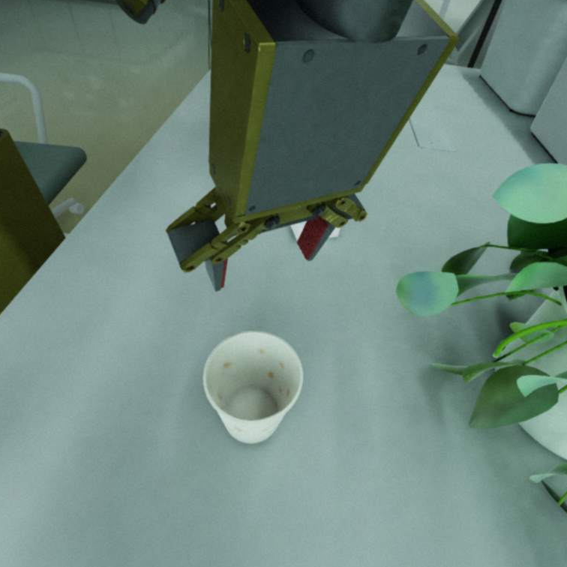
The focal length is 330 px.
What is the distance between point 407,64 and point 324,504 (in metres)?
0.31

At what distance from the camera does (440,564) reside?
0.25 meters

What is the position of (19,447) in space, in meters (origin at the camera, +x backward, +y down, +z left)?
(-0.280, 0.140, 0.226)

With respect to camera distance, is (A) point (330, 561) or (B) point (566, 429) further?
(B) point (566, 429)

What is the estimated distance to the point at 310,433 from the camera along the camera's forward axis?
12.14 inches

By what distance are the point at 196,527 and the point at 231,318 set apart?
0.20m

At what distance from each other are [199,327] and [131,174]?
13.62 inches

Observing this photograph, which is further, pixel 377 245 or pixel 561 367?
pixel 377 245

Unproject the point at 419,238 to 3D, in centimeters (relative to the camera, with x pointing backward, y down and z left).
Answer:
(-51.9, -7.2, -21.6)

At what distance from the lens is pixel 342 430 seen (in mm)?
313

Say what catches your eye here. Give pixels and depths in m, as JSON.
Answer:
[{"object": "spotted cup", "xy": [253, 367], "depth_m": 0.306}, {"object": "potted plant", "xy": [524, 378], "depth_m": 0.197}]

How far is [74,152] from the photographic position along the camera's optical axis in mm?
1243

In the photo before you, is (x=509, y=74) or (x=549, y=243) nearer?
(x=549, y=243)

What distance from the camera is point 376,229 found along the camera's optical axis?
524mm

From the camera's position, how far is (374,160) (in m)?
0.19

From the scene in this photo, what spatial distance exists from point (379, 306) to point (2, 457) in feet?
1.32

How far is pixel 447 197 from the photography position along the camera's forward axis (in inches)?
23.82

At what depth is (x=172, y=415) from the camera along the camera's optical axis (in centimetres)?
30.8
